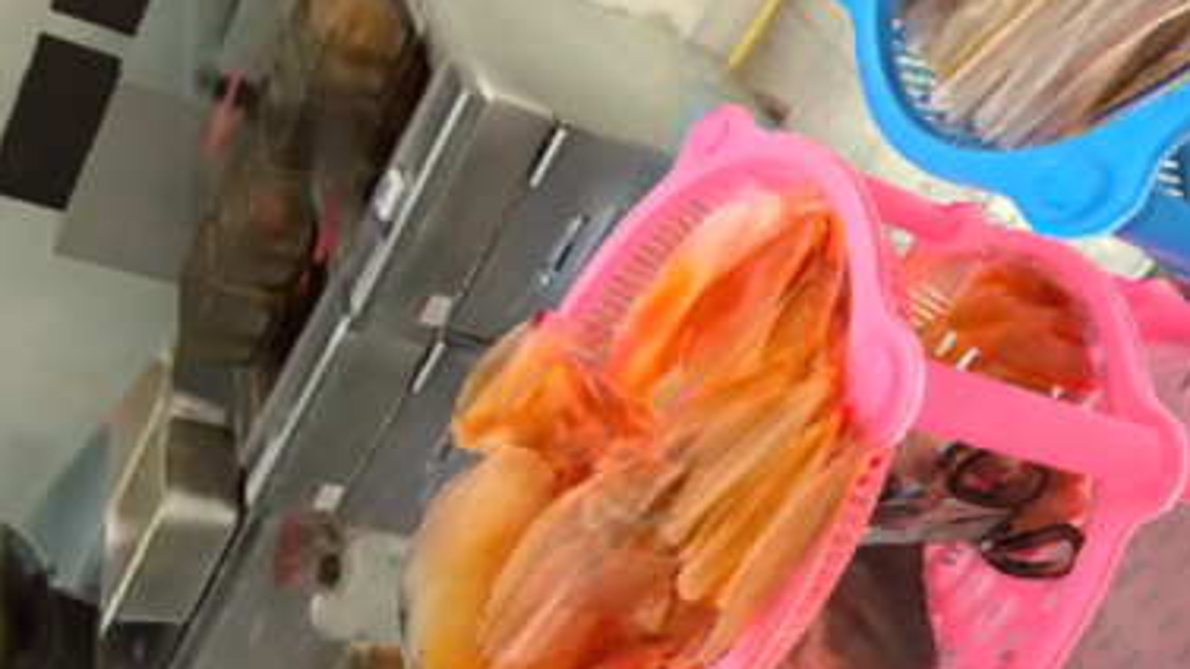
Depth reading at the orange sauce packets near (617, 632)? [mm] -> 469
Would a 30 millimetres slot accommodate the orange packet near (1002, 313) widthwise? -> No
Find the distance between the orange packet near (1002, 313) and the camera. [mm] -> 536
